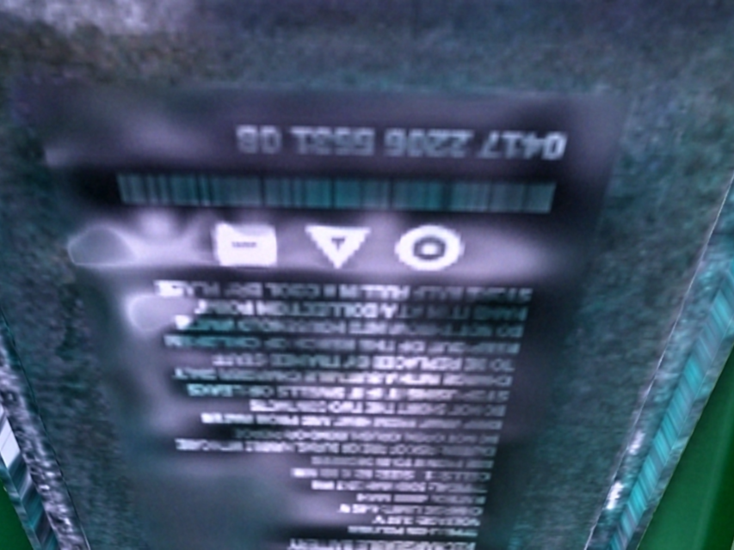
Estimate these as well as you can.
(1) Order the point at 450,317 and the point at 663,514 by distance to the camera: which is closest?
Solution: The point at 450,317 sits closer.
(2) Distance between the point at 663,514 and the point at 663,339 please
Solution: About 4.9 cm.
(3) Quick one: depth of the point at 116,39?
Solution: The point at 116,39 sits about 6.6 cm away.
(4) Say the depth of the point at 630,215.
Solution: It's about 7.7 cm away.
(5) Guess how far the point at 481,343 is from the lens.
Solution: 8.9 cm, roughly.
